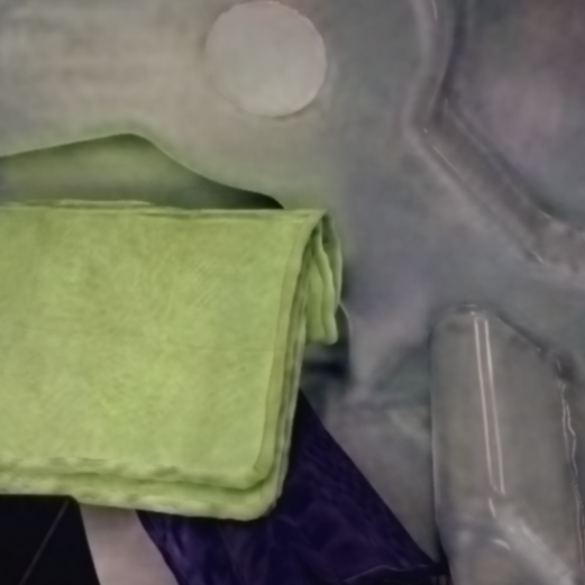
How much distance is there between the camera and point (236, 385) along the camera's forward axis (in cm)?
16.5

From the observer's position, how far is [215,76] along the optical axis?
15.9cm

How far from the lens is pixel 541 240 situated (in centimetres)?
18.3

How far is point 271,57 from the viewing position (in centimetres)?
15.4

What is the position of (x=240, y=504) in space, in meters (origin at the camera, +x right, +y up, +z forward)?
(-0.010, -0.041, 0.156)

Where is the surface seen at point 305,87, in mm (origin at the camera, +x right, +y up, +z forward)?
(3, 44, 157)

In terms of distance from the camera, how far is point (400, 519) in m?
0.195

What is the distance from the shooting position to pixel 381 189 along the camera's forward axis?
172 millimetres

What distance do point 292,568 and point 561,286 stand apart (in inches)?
3.55

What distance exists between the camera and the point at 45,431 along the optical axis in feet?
0.539

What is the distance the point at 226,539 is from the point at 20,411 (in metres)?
0.051

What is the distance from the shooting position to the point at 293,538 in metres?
0.155

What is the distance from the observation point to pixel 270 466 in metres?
0.153

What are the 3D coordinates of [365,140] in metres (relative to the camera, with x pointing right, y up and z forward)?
(0.016, 0.034, 0.165)

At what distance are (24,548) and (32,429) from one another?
12.3 centimetres

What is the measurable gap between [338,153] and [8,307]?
85 mm

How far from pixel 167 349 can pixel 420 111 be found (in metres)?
0.077
